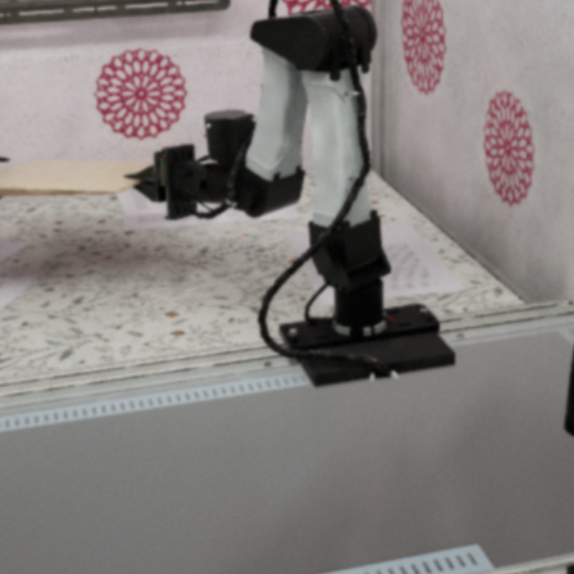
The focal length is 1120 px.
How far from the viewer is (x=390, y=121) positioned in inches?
85.64

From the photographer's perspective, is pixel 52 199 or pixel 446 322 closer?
pixel 446 322

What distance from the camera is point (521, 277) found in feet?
5.551

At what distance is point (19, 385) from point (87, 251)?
0.450m

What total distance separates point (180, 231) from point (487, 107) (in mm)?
540

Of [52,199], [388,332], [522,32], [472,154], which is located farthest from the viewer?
[52,199]

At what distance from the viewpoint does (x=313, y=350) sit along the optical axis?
4.575 feet

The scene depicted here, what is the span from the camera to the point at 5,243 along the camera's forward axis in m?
1.828

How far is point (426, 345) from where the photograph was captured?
4.579 feet

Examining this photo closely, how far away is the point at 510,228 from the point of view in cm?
170.5

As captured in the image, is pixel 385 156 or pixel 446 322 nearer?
pixel 446 322

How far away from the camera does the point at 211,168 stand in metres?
1.529

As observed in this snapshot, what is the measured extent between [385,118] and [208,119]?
0.749m

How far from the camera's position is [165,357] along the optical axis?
143.1cm

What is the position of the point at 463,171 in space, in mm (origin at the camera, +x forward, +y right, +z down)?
(1854, 294, -192)

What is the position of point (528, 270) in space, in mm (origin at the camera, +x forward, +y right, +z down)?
(1663, 361, -24)

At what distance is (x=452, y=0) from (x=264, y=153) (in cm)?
56.1

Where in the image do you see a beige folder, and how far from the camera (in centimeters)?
(101, 174), 163.9 centimeters
